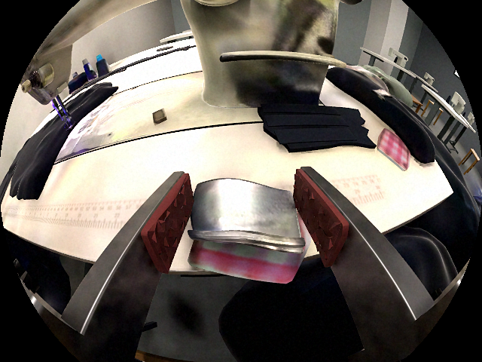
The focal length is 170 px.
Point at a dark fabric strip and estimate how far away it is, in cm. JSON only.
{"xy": [313, 135], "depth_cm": 12.6}
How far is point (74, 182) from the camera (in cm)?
11.6
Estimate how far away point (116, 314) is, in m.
0.018
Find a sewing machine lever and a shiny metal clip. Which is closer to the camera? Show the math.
Sewing machine lever: at (230, 57), depth ≈ 9.6 cm
Shiny metal clip: at (229, 221), depth ≈ 6.7 cm
Compare the depths: 6.7 < 9.6
Closer to the camera: shiny metal clip
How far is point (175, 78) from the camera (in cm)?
23.8
